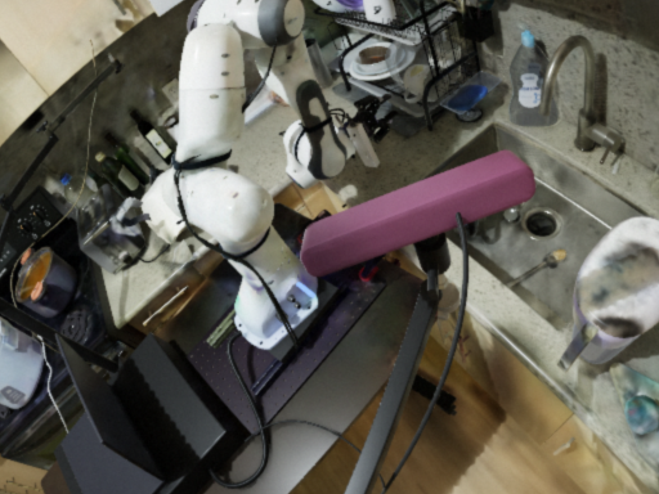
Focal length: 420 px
Q1. Where along the depth axis is the dark bottle at (147,128), counting from the camera?
A1. Somewhere near 142.9 centimeters.

Q2. depth from camera for point (131,287)
A2. About 124.6 centimeters from the camera.

Q3. Straight-line distance, the dark open case at (106,467) to point (131,287)?
A3. Roughly 61.3 centimeters in a straight line.

Q4. Is the camera more than 34 centimeters away from the dark open case at (106,467)?
A4. yes

Q5. distance camera the pitcher at (645,286)
A5. The pitcher at (645,286) sits about 45.9 centimeters away.

Q6. Not the pixel distance, the real one: how far is the dark bottle at (147,128) from the pitcher at (645,286)?
A6. Roughly 157.0 centimeters.

